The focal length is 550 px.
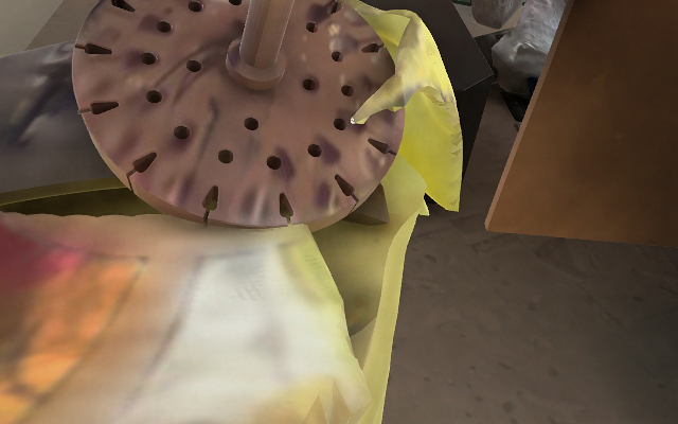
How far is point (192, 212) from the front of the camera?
0.590ft

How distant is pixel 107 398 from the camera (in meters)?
0.110

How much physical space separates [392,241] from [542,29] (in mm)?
1227

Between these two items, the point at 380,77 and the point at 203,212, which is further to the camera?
the point at 380,77

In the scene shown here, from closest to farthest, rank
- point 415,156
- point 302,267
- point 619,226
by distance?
point 302,267 → point 415,156 → point 619,226

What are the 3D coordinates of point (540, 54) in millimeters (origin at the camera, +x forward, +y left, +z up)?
(1264, -462, 361)

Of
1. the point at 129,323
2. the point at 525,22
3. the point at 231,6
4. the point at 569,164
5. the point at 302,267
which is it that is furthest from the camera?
the point at 525,22

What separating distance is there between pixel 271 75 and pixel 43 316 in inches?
4.35

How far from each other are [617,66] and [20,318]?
1.699 feet

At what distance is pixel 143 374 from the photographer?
121mm

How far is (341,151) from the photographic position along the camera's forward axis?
0.209 meters

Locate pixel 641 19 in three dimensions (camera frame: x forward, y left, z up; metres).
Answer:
(0.475, -0.261, 0.166)

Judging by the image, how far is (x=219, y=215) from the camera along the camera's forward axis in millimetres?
182

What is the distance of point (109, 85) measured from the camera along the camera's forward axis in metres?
0.193

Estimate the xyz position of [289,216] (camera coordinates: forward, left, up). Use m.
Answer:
(0.192, 0.017, -0.002)

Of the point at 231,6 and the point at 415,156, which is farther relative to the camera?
the point at 415,156

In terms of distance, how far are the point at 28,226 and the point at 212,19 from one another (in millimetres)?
104

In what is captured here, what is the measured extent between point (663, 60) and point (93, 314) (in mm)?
528

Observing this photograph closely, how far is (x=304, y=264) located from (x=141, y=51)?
103 millimetres

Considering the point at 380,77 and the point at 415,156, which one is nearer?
the point at 380,77

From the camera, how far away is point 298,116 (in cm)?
21.0

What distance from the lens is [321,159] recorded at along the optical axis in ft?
0.671

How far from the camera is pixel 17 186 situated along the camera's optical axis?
0.644 ft
